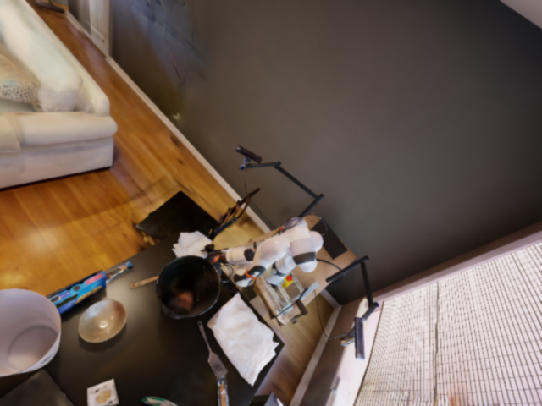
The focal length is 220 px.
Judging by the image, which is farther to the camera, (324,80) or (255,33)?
(255,33)

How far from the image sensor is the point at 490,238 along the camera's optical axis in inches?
60.53

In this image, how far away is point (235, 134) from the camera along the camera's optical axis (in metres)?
2.49

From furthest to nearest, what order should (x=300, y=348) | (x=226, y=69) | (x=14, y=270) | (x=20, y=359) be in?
(x=226, y=69), (x=300, y=348), (x=14, y=270), (x=20, y=359)

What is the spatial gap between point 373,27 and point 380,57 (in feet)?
0.63

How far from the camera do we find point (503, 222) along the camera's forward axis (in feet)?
4.82

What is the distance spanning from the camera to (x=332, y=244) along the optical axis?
1.91 m

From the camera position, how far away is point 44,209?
5.812 ft

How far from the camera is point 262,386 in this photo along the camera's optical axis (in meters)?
1.76

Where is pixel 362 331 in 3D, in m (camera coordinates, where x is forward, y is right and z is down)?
(1.004, 0.420, 0.596)

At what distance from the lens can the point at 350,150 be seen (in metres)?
1.85

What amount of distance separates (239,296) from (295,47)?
1.96 m

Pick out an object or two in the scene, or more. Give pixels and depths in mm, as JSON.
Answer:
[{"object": "blue snack box", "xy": [82, 287], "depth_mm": 891}, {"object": "black chair", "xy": [196, 218], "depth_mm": 1887}, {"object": "black bin", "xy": [181, 280], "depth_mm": 1175}, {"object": "white cloth", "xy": [228, 331], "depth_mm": 1179}, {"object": "light bowl", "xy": [102, 313], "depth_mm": 976}]

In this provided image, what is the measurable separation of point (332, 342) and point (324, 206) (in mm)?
1294

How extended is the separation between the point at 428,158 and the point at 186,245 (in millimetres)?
1772

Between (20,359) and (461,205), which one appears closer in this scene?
(20,359)

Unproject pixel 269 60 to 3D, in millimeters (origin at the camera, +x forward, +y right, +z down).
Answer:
(1959, -11, -1285)

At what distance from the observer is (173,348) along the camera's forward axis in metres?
1.03
